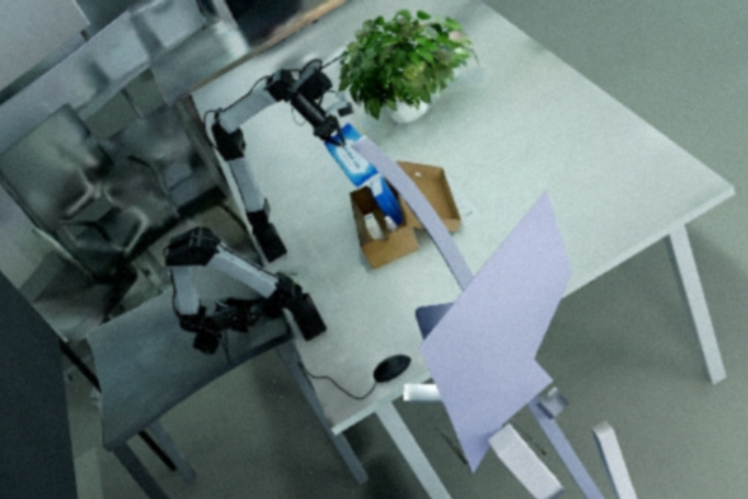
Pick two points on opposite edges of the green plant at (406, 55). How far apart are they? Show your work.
Actual size ≈ 41.7 cm
Edge pixels: (355, 102), (450, 17)
Size in pixels = √((450 - 355)² + (102 - 17)²) = 127 px
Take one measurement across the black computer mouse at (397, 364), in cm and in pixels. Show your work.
Actual size ≈ 10.7 cm
Edge pixels: (373, 377), (410, 358)
Size in pixels = √((410 - 373)² + (377 - 358)²) = 42 px
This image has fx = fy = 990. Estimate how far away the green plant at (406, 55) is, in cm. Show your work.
Depth = focal length × actual size / size in pixels = 990 × 41.7 / 127 = 325.1 cm
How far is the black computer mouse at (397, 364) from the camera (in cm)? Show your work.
Depth = focal length × actual size / size in pixels = 990 × 10.7 / 42 = 252.2 cm
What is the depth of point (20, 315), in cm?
308.2
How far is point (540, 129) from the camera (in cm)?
300.1
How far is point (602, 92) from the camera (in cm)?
299.8
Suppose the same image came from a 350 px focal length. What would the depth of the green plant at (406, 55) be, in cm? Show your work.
Depth = focal length × actual size / size in pixels = 350 × 41.7 / 127 = 114.9 cm
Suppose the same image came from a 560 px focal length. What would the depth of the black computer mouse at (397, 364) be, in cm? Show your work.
Depth = focal length × actual size / size in pixels = 560 × 10.7 / 42 = 142.7 cm
